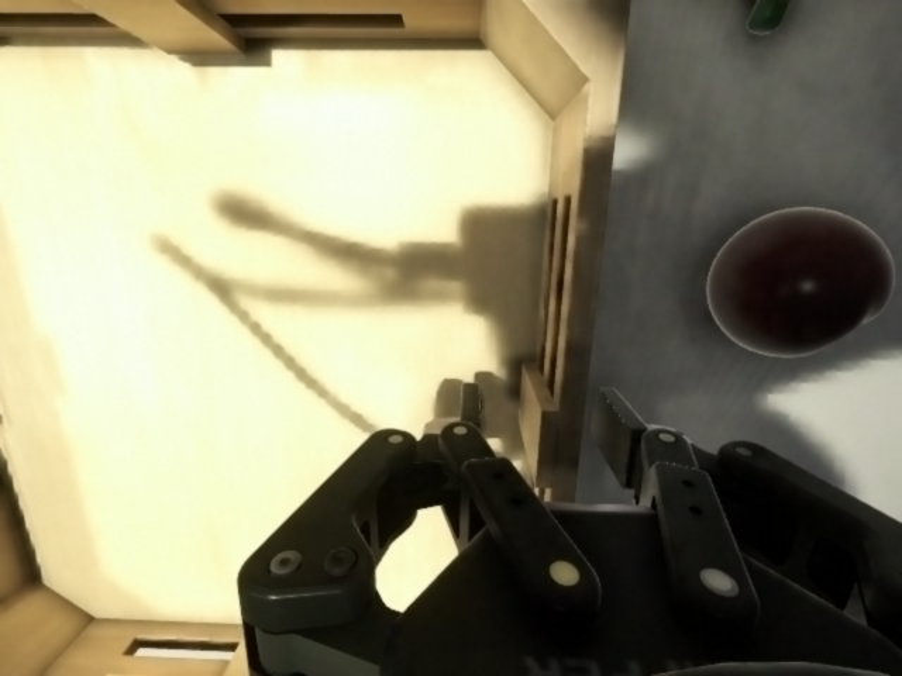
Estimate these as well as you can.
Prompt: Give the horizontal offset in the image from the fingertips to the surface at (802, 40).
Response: right: 9.5 cm

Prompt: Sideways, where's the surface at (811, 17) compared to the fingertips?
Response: right: 9.6 cm

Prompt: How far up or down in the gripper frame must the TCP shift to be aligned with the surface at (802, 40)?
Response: up: 13.5 cm

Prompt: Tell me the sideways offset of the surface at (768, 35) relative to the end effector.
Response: right: 8.2 cm

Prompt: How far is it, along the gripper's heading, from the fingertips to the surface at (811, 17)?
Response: about 2.6 cm

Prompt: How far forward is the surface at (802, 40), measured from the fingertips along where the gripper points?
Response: about 2.6 cm

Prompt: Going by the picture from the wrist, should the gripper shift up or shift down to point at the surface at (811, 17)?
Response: up

